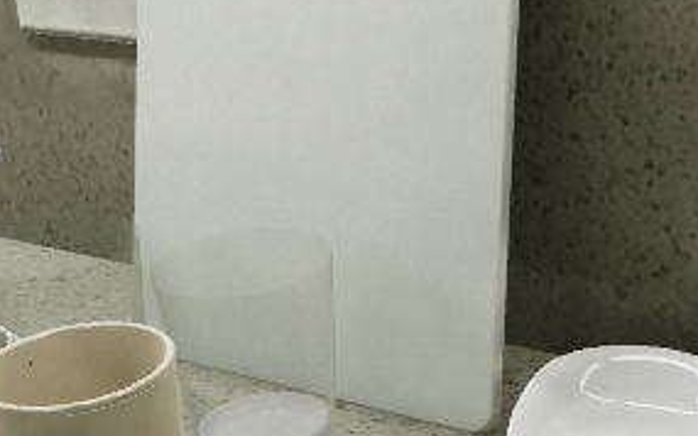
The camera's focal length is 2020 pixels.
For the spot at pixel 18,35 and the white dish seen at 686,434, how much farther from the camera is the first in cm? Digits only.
30.8
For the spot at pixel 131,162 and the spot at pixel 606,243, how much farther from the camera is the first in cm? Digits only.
21.5
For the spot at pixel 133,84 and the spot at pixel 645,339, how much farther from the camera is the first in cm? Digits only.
18.3
